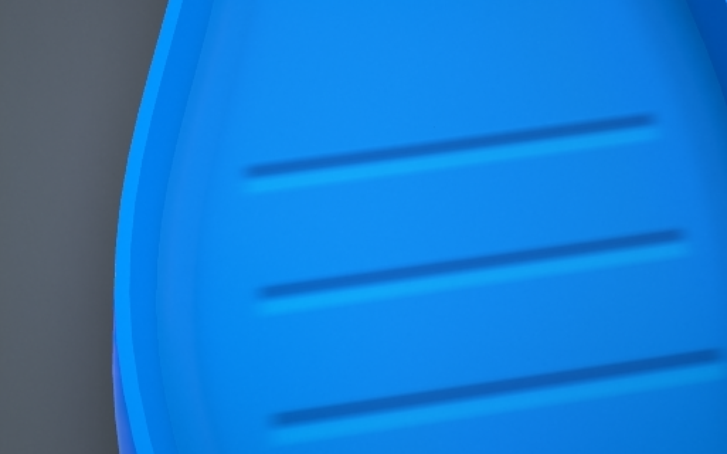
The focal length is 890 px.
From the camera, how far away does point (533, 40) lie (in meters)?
0.128

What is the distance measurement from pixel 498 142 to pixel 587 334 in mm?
29

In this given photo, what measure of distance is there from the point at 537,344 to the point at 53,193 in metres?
0.078

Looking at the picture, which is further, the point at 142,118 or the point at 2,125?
the point at 2,125

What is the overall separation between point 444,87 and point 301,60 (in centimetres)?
2.1

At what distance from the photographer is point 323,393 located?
0.368ft

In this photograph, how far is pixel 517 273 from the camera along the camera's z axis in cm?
11.9

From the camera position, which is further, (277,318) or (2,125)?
(2,125)

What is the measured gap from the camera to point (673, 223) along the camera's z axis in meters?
0.121

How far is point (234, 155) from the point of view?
0.123 m

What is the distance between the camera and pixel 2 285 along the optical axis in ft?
0.438

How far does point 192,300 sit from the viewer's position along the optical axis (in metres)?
0.117

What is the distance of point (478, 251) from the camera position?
12.0 centimetres

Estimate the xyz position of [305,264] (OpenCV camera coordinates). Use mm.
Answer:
(-8, 5, 119)

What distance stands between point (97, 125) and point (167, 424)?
5.7 cm

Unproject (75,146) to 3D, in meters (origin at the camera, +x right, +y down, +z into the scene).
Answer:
(-0.046, -0.013, 0.142)

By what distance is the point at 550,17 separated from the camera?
12.9 centimetres

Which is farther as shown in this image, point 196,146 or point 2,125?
point 2,125

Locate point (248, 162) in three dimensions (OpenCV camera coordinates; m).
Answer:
(-0.016, -0.009, 0.123)

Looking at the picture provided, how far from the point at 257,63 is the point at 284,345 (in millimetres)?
40

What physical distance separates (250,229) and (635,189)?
0.174ft
